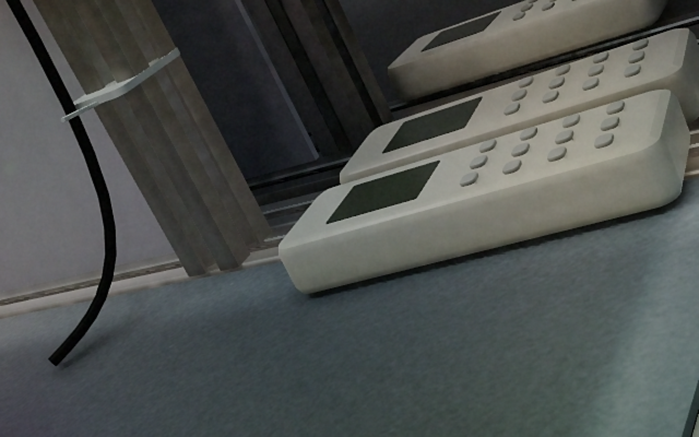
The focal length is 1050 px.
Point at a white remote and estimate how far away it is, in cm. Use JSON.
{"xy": [590, 181], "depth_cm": 30.9}
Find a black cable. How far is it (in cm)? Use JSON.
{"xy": [57, 357], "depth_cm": 41.6}
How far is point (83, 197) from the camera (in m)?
0.50
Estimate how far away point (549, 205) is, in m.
0.32
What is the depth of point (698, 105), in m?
0.35
